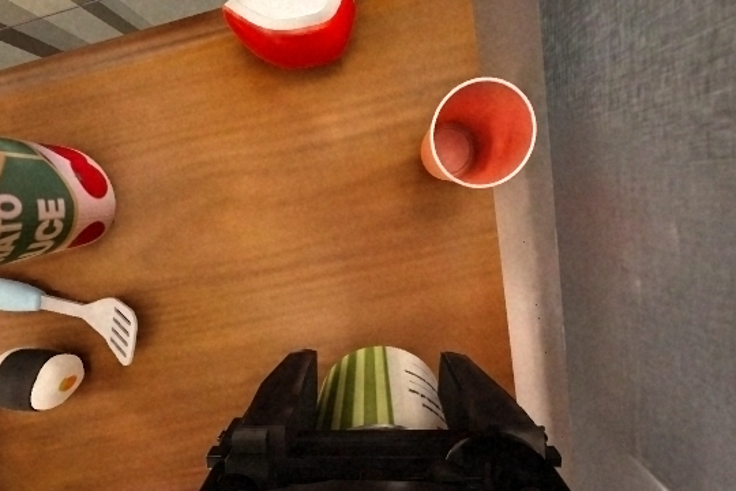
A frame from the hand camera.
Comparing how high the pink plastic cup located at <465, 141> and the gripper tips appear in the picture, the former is higher.
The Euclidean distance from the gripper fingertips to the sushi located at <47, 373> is 7.6 inches.
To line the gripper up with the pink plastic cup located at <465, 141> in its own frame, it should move 2.0 inches right and 4.3 inches up.
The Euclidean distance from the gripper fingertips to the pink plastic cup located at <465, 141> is 5.2 inches.
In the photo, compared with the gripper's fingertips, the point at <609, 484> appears lower.
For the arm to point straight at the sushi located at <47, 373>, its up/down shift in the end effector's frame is 0.9 inches down.
